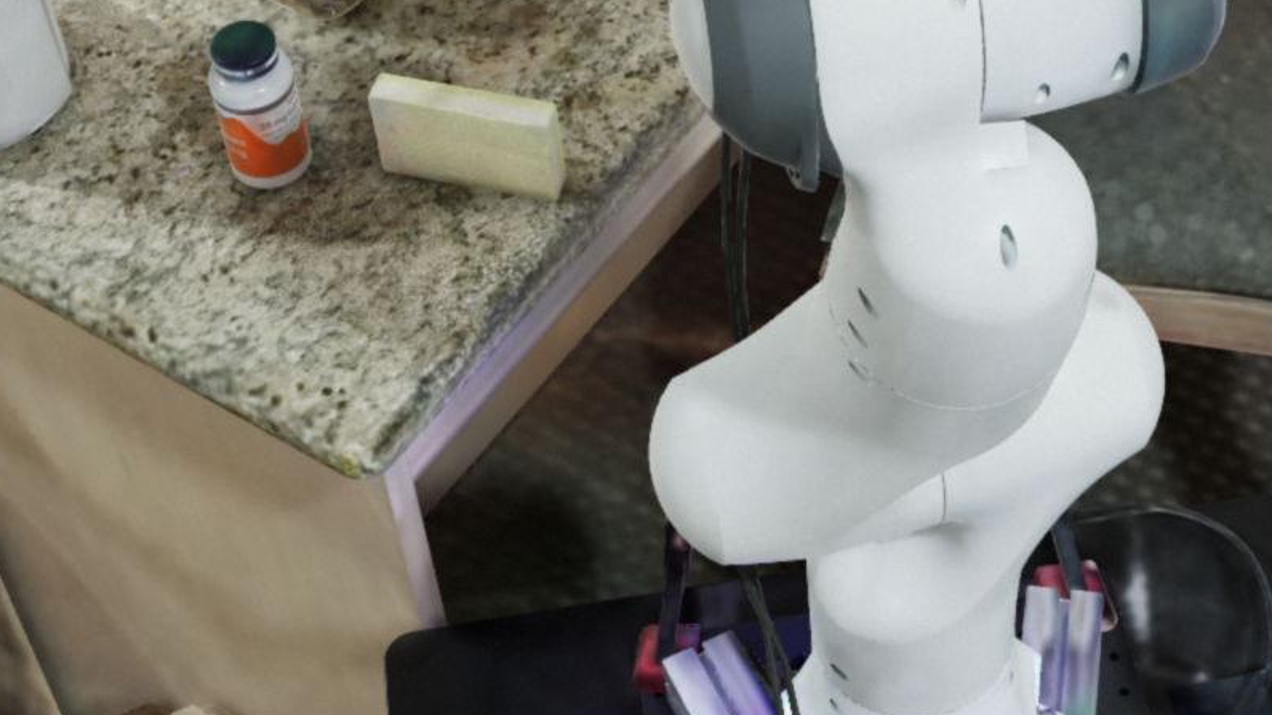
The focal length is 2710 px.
Question: Estimate the actual length of the yellow rectangular block at (517,133). Write numbers in words.
Answer: twelve centimetres

